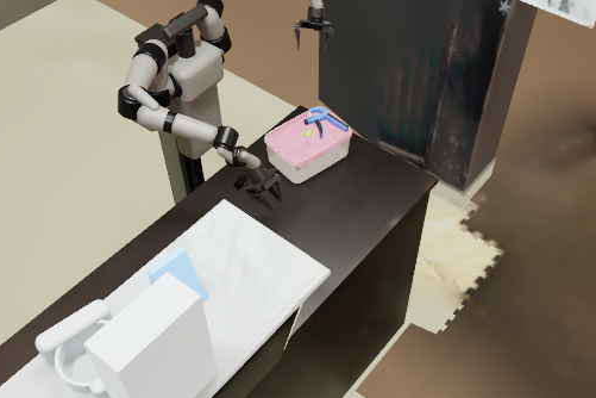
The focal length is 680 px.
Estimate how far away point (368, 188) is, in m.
2.29
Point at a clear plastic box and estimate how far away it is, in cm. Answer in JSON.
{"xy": [292, 172], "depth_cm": 224.6}
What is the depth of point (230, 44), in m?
2.34
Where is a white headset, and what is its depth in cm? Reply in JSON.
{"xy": [85, 322], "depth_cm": 147.2}
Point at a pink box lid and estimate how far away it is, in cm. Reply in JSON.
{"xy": [290, 134], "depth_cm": 228.4}
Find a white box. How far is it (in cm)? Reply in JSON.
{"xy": [164, 379], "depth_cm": 130.4}
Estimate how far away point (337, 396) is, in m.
2.70
